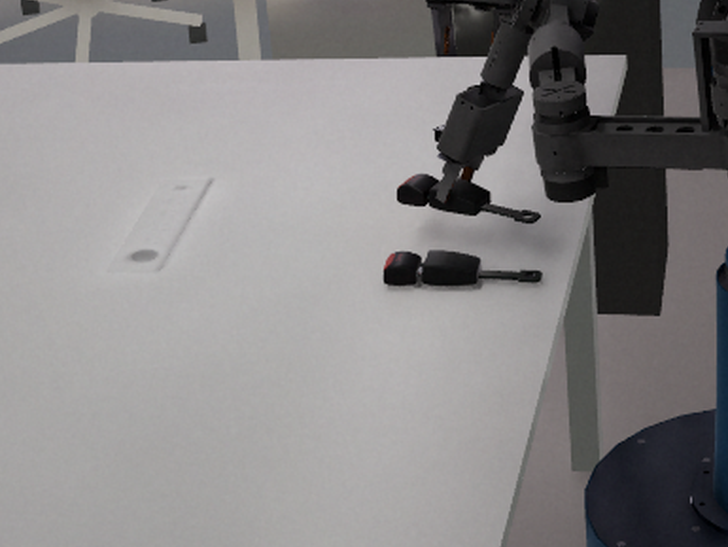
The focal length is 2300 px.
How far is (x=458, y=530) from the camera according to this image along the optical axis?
260.7 cm

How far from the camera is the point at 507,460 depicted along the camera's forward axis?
8.947 ft

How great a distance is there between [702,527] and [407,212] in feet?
2.08

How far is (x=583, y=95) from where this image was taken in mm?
2806

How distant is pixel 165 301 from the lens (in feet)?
10.36

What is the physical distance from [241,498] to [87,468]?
213 mm

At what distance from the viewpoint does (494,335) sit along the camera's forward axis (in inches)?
117.90

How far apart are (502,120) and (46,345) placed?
694 mm

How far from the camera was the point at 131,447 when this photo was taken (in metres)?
2.83

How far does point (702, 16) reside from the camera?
2903 millimetres

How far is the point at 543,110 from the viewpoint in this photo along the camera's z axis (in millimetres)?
2805

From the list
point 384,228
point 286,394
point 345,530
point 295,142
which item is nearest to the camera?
point 345,530

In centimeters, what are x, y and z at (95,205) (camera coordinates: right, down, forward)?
(-40.3, -10.2, 345.1)

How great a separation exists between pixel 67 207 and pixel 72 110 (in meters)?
0.37

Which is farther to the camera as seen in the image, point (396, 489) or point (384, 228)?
point (384, 228)

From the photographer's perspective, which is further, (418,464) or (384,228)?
(384,228)

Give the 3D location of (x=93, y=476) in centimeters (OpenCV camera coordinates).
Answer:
(-32.7, 24.4, 277.8)
